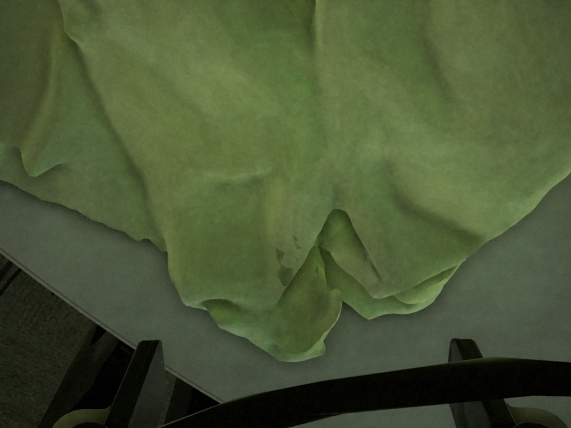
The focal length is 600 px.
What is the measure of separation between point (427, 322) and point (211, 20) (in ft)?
0.459

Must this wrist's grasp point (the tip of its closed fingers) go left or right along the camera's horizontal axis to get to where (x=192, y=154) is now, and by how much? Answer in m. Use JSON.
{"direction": "left", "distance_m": 0.033}

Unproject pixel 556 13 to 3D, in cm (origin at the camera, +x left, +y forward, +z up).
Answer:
(-5.5, 12.1, 4.1)

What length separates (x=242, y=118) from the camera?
162 millimetres

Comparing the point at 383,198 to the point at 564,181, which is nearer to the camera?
the point at 383,198

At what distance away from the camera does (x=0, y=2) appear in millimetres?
172

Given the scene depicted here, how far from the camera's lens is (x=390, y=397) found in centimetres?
6.8

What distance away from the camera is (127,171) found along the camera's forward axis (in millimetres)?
196

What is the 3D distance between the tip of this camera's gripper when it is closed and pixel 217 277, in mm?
34

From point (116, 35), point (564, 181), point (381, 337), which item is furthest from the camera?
point (381, 337)

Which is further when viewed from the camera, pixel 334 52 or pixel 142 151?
pixel 142 151

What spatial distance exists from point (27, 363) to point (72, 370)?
0.880m

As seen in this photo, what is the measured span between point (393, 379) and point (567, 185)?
0.537ft

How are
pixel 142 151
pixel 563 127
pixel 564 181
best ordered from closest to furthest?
pixel 563 127, pixel 142 151, pixel 564 181

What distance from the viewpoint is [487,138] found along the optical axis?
0.459ft

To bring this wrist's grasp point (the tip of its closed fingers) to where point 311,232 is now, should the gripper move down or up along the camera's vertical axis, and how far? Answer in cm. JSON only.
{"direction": "up", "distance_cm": 3.5}

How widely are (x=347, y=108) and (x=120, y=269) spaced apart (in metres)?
0.112

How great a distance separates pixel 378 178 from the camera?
0.539 ft

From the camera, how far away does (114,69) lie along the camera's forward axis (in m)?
0.166

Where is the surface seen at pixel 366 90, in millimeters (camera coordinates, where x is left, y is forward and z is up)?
(-19, 144, 30)

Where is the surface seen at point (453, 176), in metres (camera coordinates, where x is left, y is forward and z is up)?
(-0.043, 0.154, 0.010)

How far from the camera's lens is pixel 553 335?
0.751 feet

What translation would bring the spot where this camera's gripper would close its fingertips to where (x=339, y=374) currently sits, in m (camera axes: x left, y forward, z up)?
(-0.015, 0.046, -0.023)

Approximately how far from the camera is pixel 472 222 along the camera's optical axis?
0.166 m

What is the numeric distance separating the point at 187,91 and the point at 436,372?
0.115 meters

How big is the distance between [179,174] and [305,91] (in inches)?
1.92

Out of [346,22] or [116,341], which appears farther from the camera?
[116,341]
